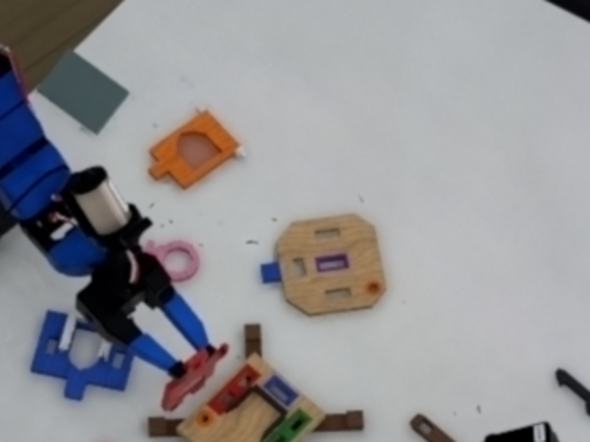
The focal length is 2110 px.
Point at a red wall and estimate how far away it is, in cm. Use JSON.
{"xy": [197, 377], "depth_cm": 165.5}
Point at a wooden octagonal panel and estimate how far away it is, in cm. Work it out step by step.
Location: (353, 232)
Opposite edges: (260, 274), (381, 258)
Size in the image = sqrt((381 - 260)^2 + (274 - 258)^2) = 122 px
Real size ≈ 10.3 cm
Distance = focal length * real size / size in the image = 2110 * 10.3 / 122 = 178.1 cm
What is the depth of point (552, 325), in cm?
178.4
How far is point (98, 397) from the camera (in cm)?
174.3
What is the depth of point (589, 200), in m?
1.831
